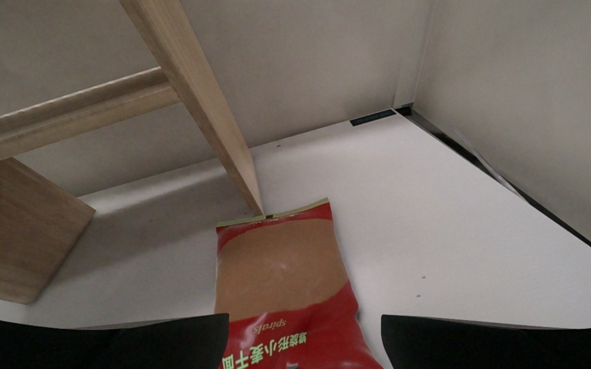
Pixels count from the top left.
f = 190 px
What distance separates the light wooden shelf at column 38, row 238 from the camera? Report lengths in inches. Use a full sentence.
Relative to the camera, the light wooden shelf at column 38, row 238 sits at a depth of 12.9 inches.
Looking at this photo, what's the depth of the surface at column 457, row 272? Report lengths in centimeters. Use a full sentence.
The range from the camera to the surface at column 457, row 272 is 20.8 centimeters.
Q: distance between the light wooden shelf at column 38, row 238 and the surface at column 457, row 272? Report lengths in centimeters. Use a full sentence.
In the real scene, the light wooden shelf at column 38, row 238 and the surface at column 457, row 272 are separated by 64.4 centimeters, point to point.
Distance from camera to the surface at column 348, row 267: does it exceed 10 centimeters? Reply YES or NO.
YES
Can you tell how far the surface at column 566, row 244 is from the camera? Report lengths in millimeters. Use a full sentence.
The depth of the surface at column 566, row 244 is 205 millimeters.
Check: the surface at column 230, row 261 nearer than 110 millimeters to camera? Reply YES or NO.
NO
